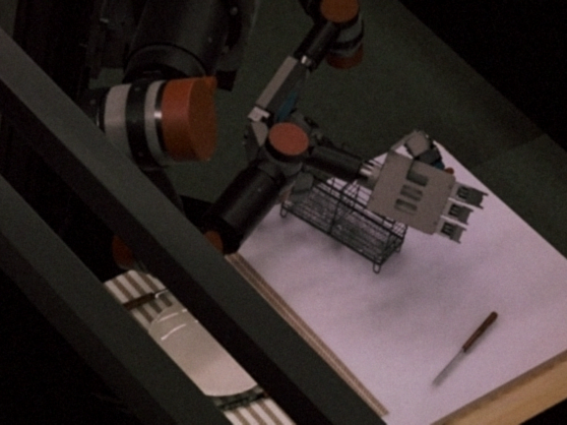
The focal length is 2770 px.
The brown handled knife at (x=464, y=347) lies at roughly 14.6 feet from the camera.
The point at (x=346, y=128) lies at roughly 19.2 feet from the camera.
The black wire utensil holder at (x=379, y=264) lies at roughly 14.9 feet from the camera.
The point at (x=252, y=14) lies at roughly 14.0 feet from the camera.
The point at (x=376, y=235) lies at roughly 15.2 feet from the camera.
The point at (x=395, y=337) lies at roughly 14.6 feet from the camera.
The distance between the camera and the point at (x=478, y=36) comes out to 18.9 feet.
In the real scene, the point at (x=252, y=14) and the brown handled knife at (x=464, y=347) are separated by 2.1 feet, point to point.
